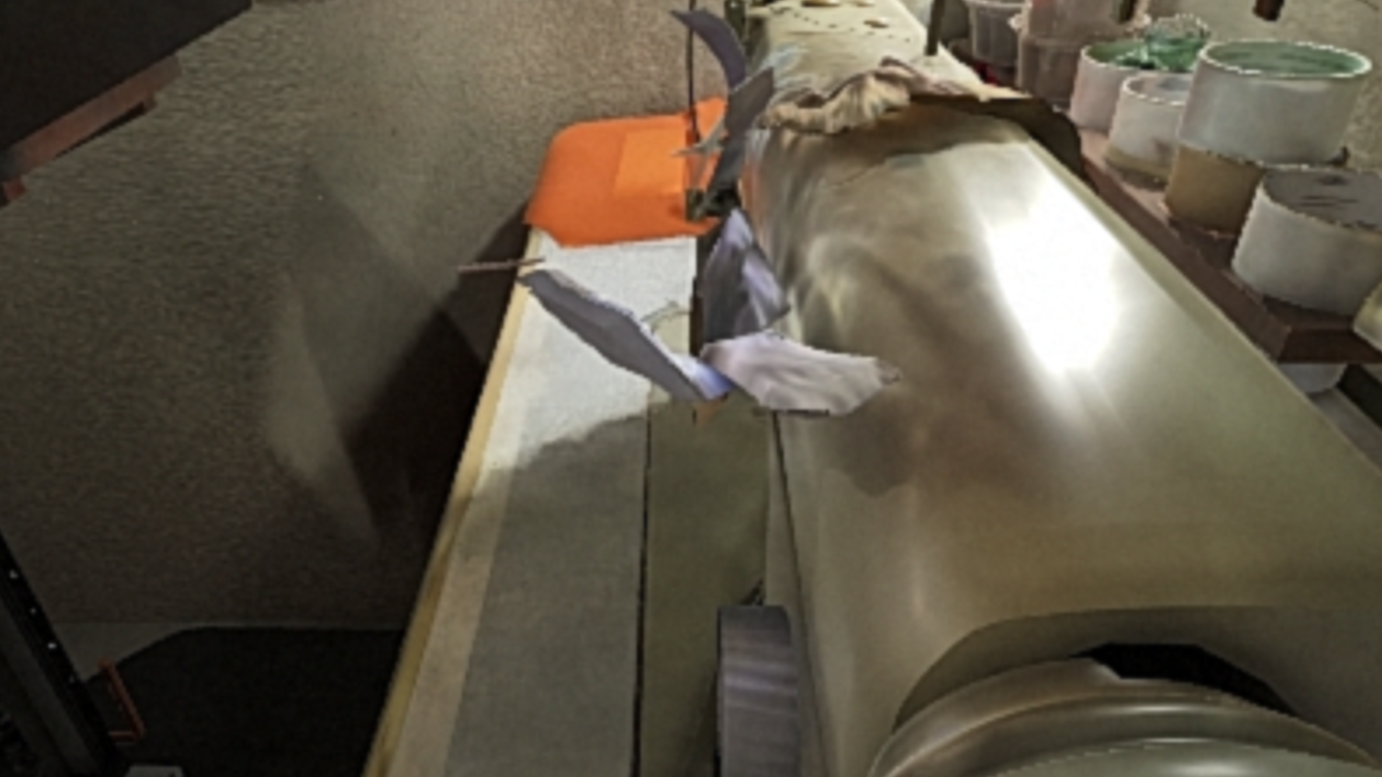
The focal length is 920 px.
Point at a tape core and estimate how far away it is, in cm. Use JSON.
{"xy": [1306, 110], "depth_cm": 48.9}
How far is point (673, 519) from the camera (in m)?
0.458
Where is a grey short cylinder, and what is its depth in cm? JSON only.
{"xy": [743, 642], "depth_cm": 20.9}
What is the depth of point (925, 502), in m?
0.148
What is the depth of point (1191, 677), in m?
0.124
